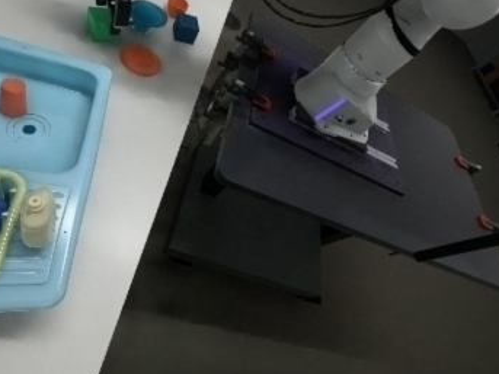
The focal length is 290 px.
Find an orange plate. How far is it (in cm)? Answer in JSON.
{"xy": [146, 61], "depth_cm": 70.0}
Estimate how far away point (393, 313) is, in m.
1.551
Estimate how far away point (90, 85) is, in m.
0.531
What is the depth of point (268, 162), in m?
0.583
